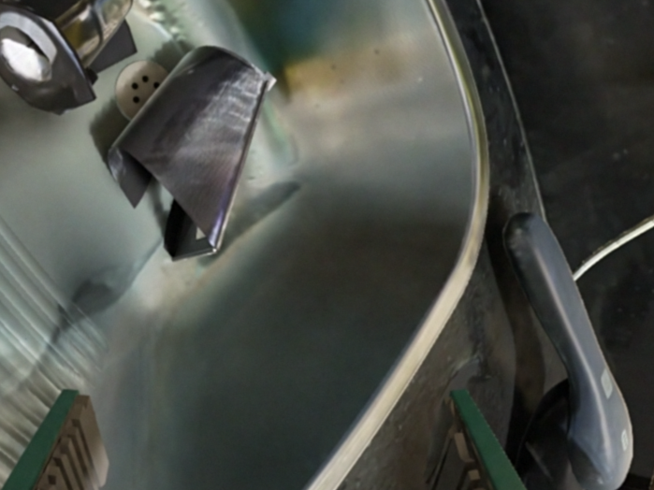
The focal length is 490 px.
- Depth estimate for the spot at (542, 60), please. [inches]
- 13.6 inches
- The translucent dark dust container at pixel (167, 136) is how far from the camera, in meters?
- 0.285 meters
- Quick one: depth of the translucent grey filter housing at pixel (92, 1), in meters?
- 0.249 meters
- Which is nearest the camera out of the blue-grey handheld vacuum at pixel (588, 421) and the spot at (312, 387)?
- the spot at (312, 387)
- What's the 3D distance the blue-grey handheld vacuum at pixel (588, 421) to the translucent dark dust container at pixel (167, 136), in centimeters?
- 40.2 centimeters
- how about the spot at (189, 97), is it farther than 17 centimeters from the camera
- yes
